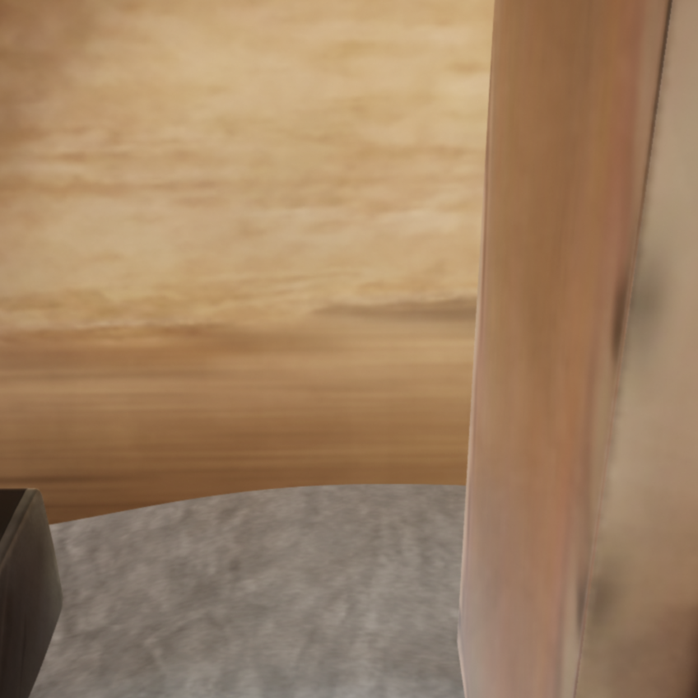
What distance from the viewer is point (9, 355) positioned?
31.23 inches

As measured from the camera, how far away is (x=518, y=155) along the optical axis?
0.523 feet

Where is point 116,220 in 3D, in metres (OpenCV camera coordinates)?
(-0.170, -0.094, 0.742)

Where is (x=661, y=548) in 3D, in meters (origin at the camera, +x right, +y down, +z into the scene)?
(0.035, 0.022, 0.112)

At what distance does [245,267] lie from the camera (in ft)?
2.494

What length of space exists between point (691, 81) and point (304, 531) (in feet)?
1.717

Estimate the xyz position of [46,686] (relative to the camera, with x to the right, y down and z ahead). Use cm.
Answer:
(-15.5, 17.3, 51.2)

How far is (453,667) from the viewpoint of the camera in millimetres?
500

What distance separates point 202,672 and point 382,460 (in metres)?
0.356

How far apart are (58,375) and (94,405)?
0.037 m

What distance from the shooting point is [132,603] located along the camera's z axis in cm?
55.4

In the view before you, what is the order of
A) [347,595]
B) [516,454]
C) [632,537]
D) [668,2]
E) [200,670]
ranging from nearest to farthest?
1. [668,2]
2. [632,537]
3. [516,454]
4. [200,670]
5. [347,595]

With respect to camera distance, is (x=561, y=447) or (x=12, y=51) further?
(x=12, y=51)

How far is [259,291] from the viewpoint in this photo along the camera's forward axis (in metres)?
0.769

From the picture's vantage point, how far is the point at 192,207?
738 mm

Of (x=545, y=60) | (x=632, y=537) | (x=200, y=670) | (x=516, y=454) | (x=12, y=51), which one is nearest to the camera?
(x=632, y=537)

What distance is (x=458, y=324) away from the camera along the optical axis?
78.3 centimetres

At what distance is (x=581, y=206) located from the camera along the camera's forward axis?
0.117m

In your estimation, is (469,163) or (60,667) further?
(469,163)

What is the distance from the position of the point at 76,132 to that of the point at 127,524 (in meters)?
0.281

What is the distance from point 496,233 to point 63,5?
57.4cm

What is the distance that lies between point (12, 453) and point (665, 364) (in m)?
0.802

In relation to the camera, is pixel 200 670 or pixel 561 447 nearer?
pixel 561 447
